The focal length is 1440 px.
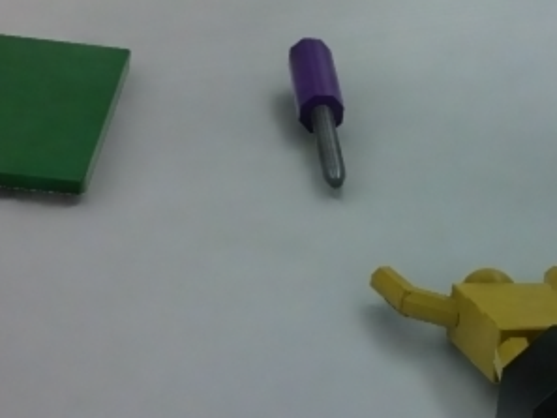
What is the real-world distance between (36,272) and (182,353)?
1.40 inches

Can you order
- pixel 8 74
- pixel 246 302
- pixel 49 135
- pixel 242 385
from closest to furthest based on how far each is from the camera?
pixel 242 385 < pixel 246 302 < pixel 49 135 < pixel 8 74

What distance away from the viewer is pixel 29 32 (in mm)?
365

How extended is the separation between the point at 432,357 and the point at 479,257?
0.040 meters

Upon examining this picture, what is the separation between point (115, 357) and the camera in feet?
0.782

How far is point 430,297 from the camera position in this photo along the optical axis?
248mm

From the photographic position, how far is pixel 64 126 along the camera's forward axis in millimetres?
304

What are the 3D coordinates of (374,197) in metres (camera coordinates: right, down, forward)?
(0.020, -0.002, 0.301)

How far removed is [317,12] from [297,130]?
0.083 metres

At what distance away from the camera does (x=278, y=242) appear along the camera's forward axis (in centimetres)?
27.9

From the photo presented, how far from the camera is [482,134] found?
33.7 cm

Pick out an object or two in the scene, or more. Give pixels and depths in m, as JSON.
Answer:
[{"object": "purple cylinder", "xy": [304, 70], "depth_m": 0.332}]

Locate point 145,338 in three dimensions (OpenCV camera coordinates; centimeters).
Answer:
(-2.2, 2.2, 24.4)

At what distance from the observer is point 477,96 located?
358 millimetres

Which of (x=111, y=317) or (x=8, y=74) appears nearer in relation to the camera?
(x=111, y=317)

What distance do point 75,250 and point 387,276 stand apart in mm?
58

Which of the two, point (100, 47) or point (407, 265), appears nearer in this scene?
point (407, 265)

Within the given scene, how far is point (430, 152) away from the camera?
32.5 cm
